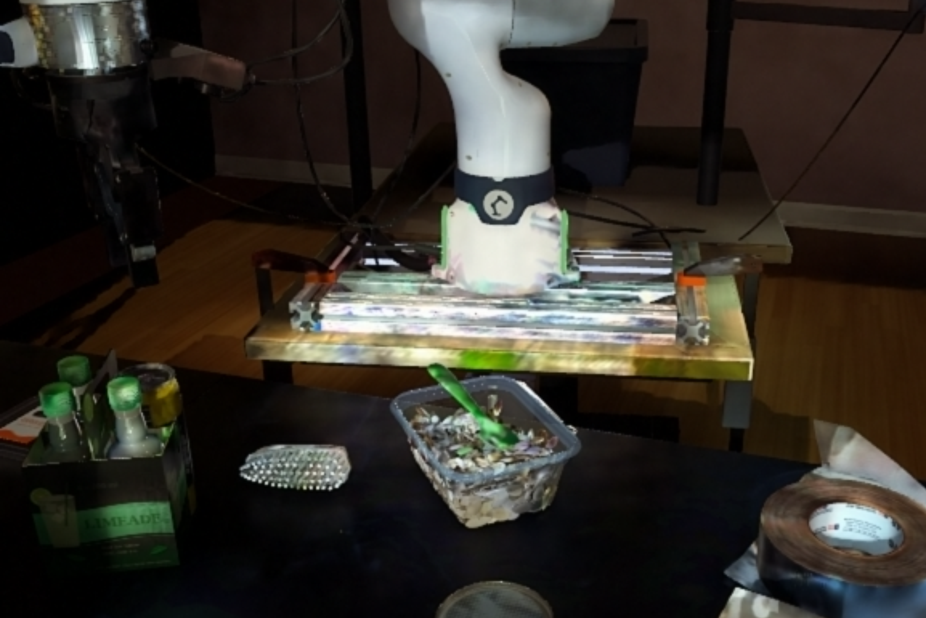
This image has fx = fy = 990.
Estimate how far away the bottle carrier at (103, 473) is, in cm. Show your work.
Real size ≈ 17.0 cm
Edge pixels: (89, 381), (118, 571)
Size in pixels = sqrt((118 - 89)^2 + (571 - 381)^2) = 192 px
Depth = focal length * real size / size in pixels = 990 * 17.0 / 192 = 87.7 cm
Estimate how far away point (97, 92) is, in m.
0.751
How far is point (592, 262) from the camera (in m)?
1.354
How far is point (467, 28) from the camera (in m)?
1.069
